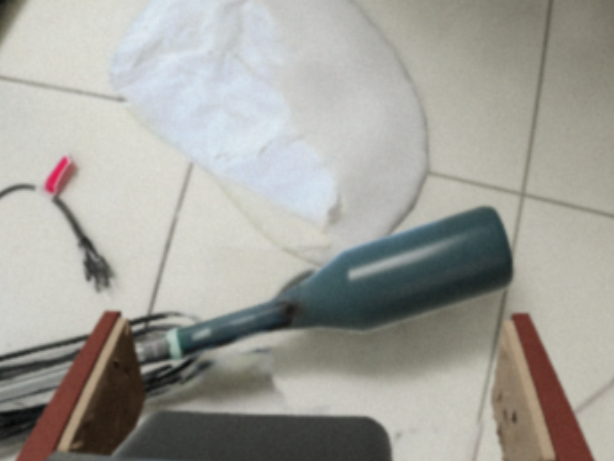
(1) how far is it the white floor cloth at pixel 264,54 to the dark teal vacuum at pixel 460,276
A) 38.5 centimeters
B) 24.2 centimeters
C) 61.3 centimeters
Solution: A)
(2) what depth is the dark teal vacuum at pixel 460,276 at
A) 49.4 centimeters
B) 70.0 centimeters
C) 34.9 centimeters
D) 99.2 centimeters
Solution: B)
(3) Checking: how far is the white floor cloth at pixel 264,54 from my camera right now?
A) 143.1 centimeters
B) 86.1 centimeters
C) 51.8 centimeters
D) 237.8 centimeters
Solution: B)
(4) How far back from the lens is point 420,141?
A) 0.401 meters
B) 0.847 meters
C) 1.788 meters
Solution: B)
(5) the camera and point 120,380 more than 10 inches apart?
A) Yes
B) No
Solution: B)
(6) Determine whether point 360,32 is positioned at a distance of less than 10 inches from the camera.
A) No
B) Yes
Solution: A)
